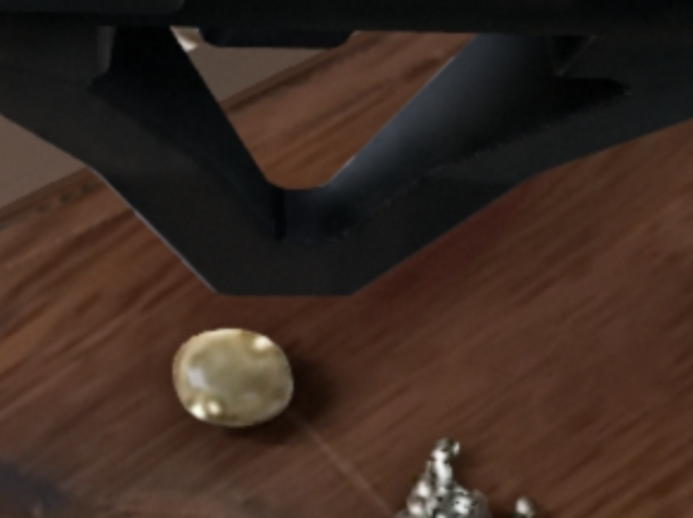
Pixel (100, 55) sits 12 centimetres from the camera.
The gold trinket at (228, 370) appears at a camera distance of 23 centimetres.
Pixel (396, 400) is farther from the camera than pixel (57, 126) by 10 centimetres.
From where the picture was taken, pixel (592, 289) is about 25 centimetres away.
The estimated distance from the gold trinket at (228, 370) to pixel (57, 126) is 9 centimetres.
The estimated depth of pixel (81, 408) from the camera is 24 centimetres.
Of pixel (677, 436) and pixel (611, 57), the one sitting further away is pixel (677, 436).
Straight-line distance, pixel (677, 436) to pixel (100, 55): 14 centimetres.
